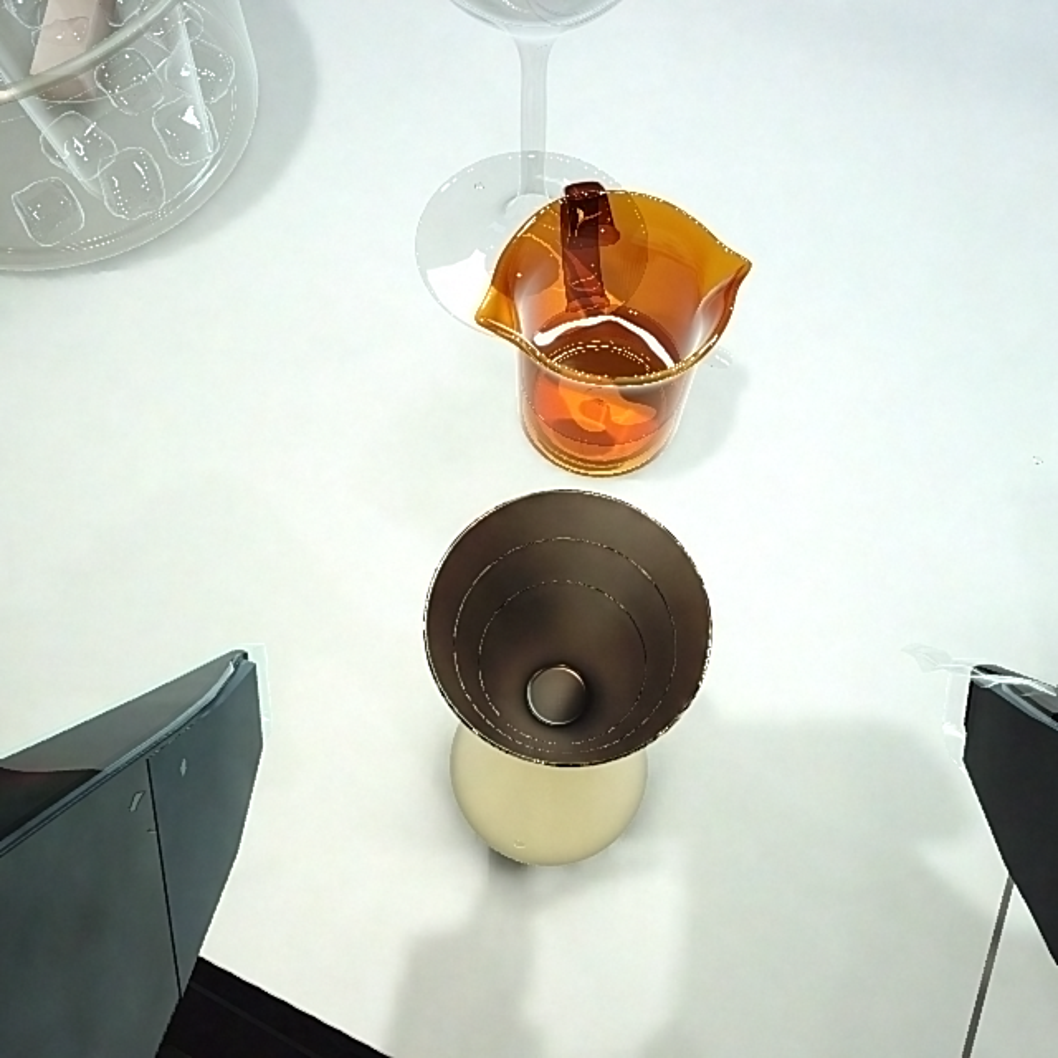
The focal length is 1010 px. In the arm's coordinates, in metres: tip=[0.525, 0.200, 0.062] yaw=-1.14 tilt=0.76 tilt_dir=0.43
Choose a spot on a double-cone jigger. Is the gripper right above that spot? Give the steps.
Double-cone jigger: at (518, 648)
Going straight down, the gripper lands at: (570, 755)
Offset right in the image: about -0.008 m
Offset up in the image: about 0.025 m
Image right, in the arm's axes = (cos(yaw), sin(yaw)) = (cos(-1.14), sin(-1.14)) = (0.418, -0.909)
Image up, in the arm's axes = (-sin(yaw), cos(yaw)) = (0.909, 0.418)
Move = offset right * image right + offset up * image up = -0.008 * (0.418, -0.909) + 0.025 * (0.909, 0.418) = (0.019, 0.018) m
Goal = tip + move = (0.525, 0.200) + (0.019, 0.018) = (0.544, 0.218) m
Distance to move = sqrt(0.019^2 + 0.018^2) = 0.026 m
Lined up (within 0.02 m)? 0.026 >= 0.02, so no
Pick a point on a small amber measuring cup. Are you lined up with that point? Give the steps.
Small amber measuring cup: at (629, 343)
Going straight down, the gripper lands at: (570, 755)
Offset right in the image: about 0.024 m
Offset up in the image: about 0.138 m
Image right, in the arm's axes = (cos(yaw), sin(yaw)) = (cos(-1.14), sin(-1.14)) = (0.418, -0.909)
Image up, in the arm's axes = (-sin(yaw), cos(yaw)) = (0.909, 0.418)
Move = offset right * image right + offset up * image up = 0.024 * (0.418, -0.909) + 0.138 * (0.909, 0.418) = (0.135, 0.036) m
Goal = tip + move = (0.525, 0.200) + (0.135, 0.036) = (0.660, 0.236) m
Distance to move = sqrt(0.135^2 + 0.036^2) = 0.140 m
Lined up (within 0.02 m)? 0.140 >= 0.02, so no
